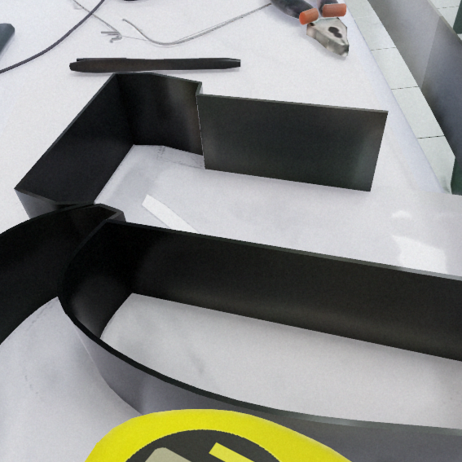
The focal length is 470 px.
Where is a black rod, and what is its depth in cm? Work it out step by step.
Pixel: (229, 61)
Edge pixels: (133, 65), (241, 63)
Size in pixels = √((241 − 133)² + (65 − 63)²) = 108 px
Actual size ≈ 8.7 cm
Distance from the camera = focal length × actual size / size in pixels = 470 × 8.7 / 108 = 37.9 cm
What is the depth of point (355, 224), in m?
0.25
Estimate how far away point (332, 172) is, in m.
0.26
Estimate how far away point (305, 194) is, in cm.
26.8
